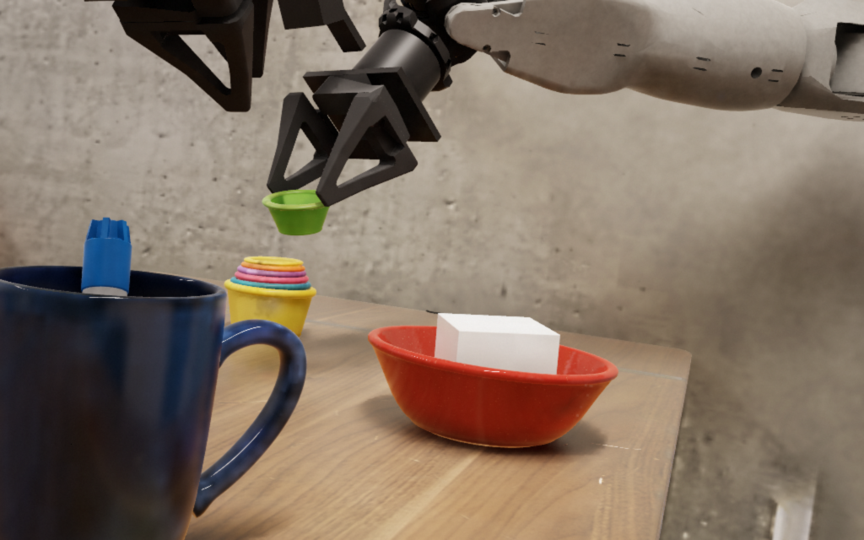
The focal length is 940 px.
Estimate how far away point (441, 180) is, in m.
1.21
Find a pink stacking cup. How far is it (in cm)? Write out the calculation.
Position in the image: (283, 280)
Endpoints: (235, 276), (307, 281)
Size in the image = sqrt((307 - 235)^2 + (281 - 276)^2) = 72 px
True size ≈ 6.7 cm
Depth = focal length * true size / size in the image = 940 * 6.7 / 72 = 87.5 cm
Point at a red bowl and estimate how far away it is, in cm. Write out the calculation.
Position in the image: (463, 394)
Endpoints: (384, 374), (591, 405)
Size in the image = sqrt((591 - 384)^2 + (405 - 374)^2) = 209 px
True size ≈ 12.9 cm
Depth = focal length * true size / size in the image = 940 * 12.9 / 209 = 58.0 cm
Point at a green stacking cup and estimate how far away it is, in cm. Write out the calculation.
Position in the image: (307, 206)
Endpoints: (270, 212), (327, 212)
Size in the image = 327 - 270 = 57 px
True size ≈ 4.0 cm
Depth = focal length * true size / size in the image = 940 * 4.0 / 57 = 66.0 cm
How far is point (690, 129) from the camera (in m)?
1.12
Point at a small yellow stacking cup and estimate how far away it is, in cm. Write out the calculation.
Position in the image: (298, 263)
Endpoints: (243, 259), (302, 263)
Size in the image = sqrt((302 - 243)^2 + (263 - 259)^2) = 59 px
True size ≈ 5.5 cm
Depth = focal length * true size / size in the image = 940 * 5.5 / 59 = 87.6 cm
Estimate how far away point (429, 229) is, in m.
1.22
